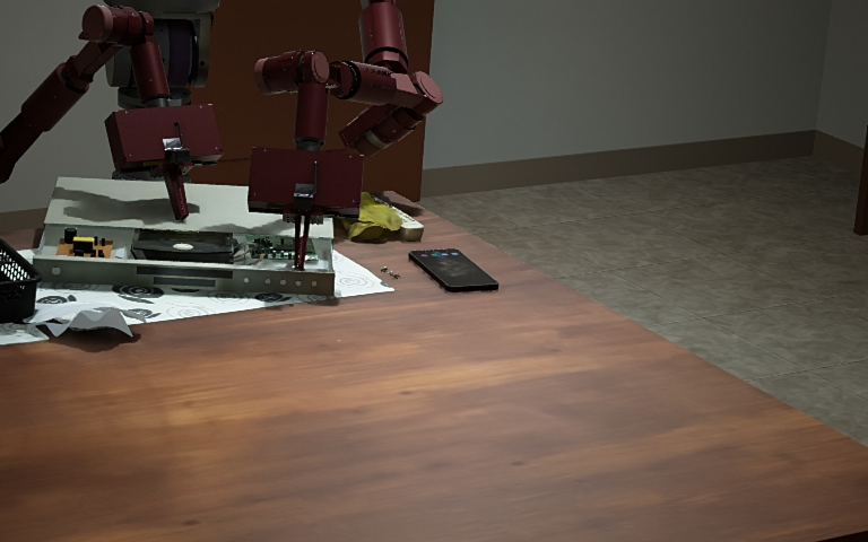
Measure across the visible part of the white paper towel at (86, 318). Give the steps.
Actual span ≈ 16.5 cm
Edges: (24, 318), (145, 318)
Span in pixels = 145 − 24 = 121 px
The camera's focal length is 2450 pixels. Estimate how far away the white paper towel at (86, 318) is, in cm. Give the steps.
Depth = focal length × actual span ÷ span in pixels = 2450 × 16.5 ÷ 121 = 334.1 cm
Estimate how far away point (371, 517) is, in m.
2.81
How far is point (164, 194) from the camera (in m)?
3.80
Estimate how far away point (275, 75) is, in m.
3.60
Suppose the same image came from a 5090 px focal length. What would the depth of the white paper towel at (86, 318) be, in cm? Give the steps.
Depth = focal length × actual span ÷ span in pixels = 5090 × 16.5 ÷ 121 = 694.1 cm
